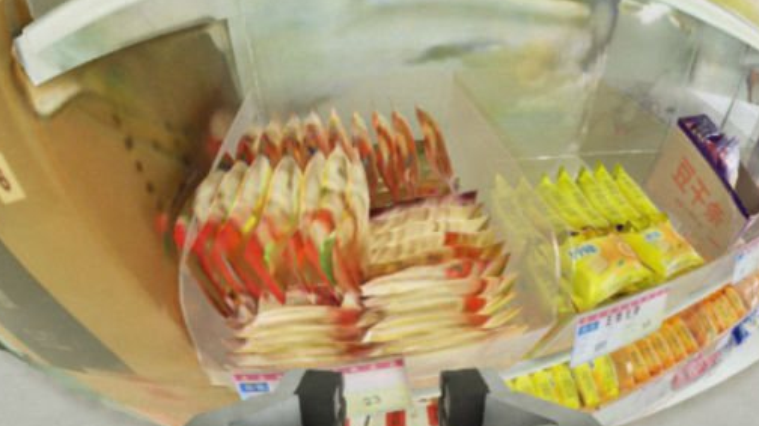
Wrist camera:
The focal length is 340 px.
Camera view: the snack at column 351, row 243 left or right of the gripper?
Answer: left
image from the wrist: is it up or down to get on the snack at column 351, row 243
Answer: up
Is pixel column 184, row 158 at a distance of less than 600 mm from the tips of the gripper fingers? Return a boolean.
Answer: true
Compute the left/right, up/down and forward/back components of the move to pixel column 161, row 222, in the hand frame. Report lengths in millimeters.
Answer: left 158, up 44, forward 108
To get my fingers lined up with pixel column 210, row 219, which way and how far do I move sideways, in millimeters?
Answer: left 119
